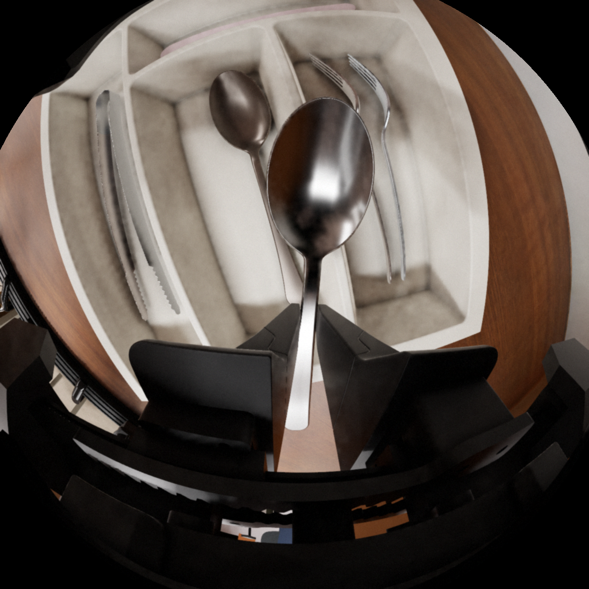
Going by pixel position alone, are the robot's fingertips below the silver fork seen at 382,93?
Yes.
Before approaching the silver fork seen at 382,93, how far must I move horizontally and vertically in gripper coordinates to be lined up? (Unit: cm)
Go 5.7 centimeters to the right and 14.0 centimeters up.
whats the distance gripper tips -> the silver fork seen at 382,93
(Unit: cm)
Around 16.2 centimeters, I'd say.
